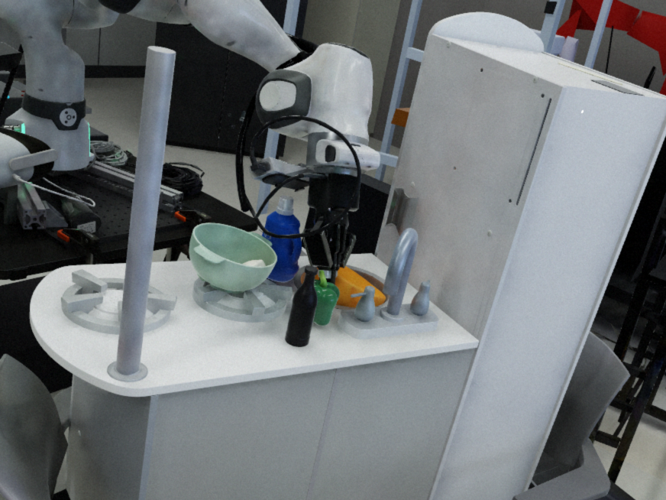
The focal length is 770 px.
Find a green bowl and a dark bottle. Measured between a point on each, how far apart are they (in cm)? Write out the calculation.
Green bowl: at (218, 258), depth ≈ 98.8 cm
Dark bottle: at (305, 306), depth ≈ 97.7 cm
Gap across the image ≈ 12.8 cm
Depth gap = 98.8 - 97.7 = 1.1 cm
Straight-line distance = sqrt(gap across the image^2 + depth gap^2) = sqrt(12.8^2 + 1.1^2) = 12.8 cm
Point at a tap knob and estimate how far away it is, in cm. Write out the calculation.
Location: (422, 294)
Opposite edges: (419, 315), (421, 283)
Size in the image = sqrt((421 - 419)^2 + (315 - 283)^2) = 32 px
Physical size ≈ 4.8 cm
Depth = focal length * physical size / size in the image = 770 * 4.8 / 32 = 115.5 cm
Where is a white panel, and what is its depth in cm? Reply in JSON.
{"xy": [477, 25], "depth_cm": 123.4}
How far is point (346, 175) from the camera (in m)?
1.09
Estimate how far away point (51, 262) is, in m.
1.37
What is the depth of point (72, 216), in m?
1.47
